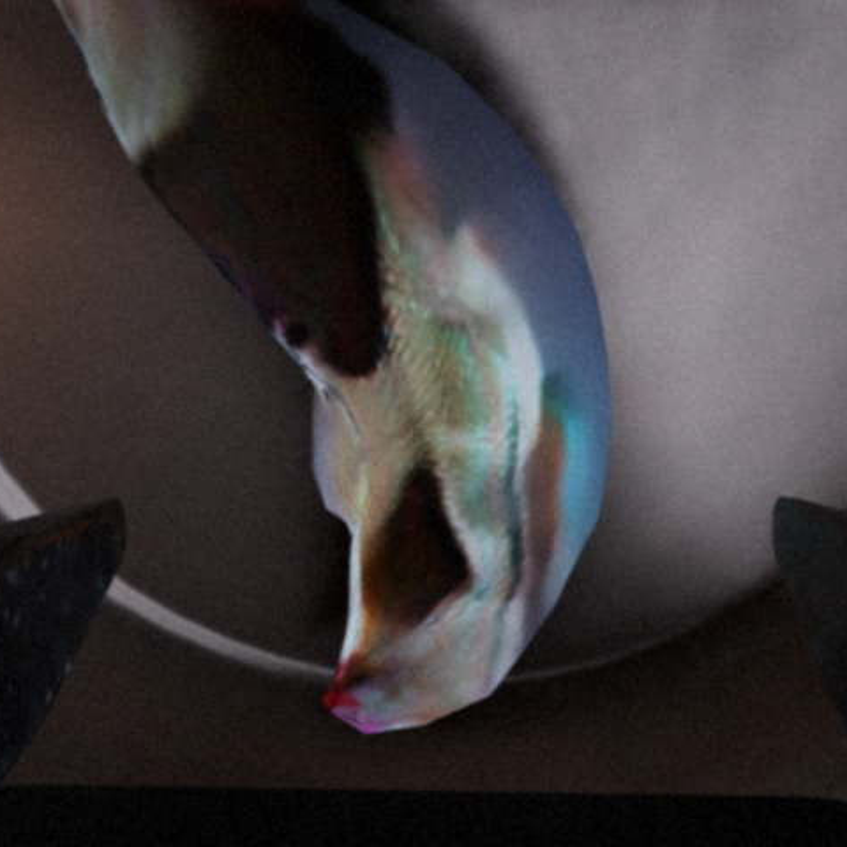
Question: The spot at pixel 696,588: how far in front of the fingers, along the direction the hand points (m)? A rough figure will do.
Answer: approx. 0.07 m

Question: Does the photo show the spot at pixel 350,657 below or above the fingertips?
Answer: below

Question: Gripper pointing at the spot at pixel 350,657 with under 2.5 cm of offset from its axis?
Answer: nope

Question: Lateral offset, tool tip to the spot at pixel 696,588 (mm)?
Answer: 46 mm to the right

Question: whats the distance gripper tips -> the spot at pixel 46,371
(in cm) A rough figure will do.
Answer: approx. 9 cm

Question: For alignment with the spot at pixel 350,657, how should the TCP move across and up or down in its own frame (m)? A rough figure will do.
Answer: 0.02 m to the left, 0.05 m down

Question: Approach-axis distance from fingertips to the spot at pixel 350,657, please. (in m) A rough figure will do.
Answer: approx. 0.05 m

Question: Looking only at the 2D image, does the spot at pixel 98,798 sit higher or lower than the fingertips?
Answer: lower

